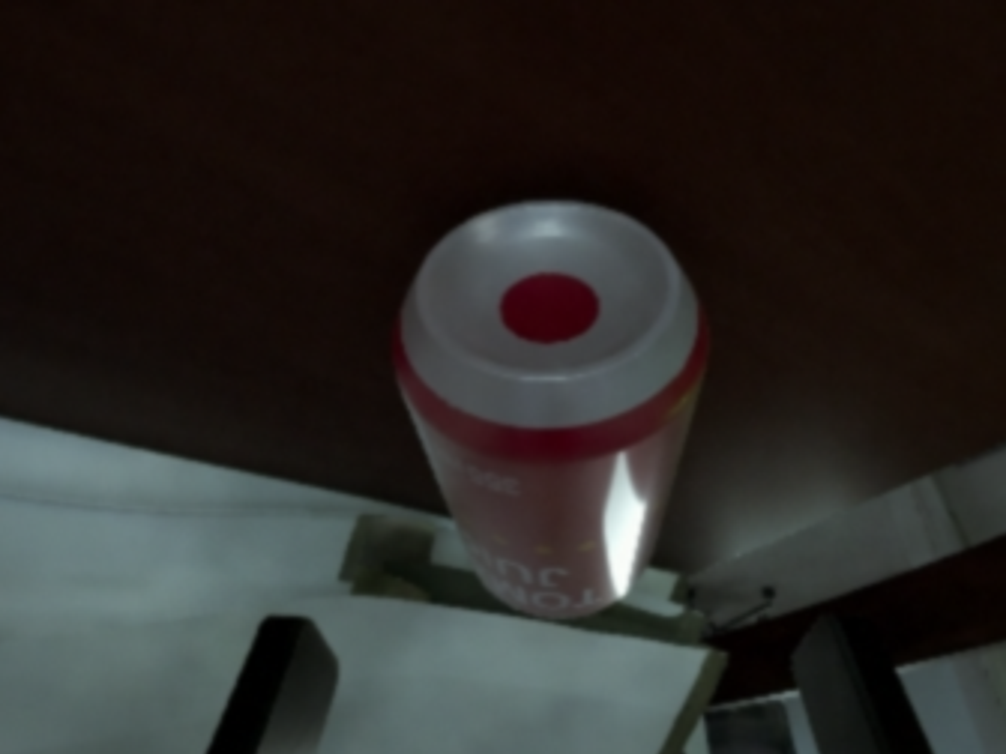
**Could a parallel gripper set to 10 centimetres close around the red juice can?
(a) Yes (b) No**
(a) Yes

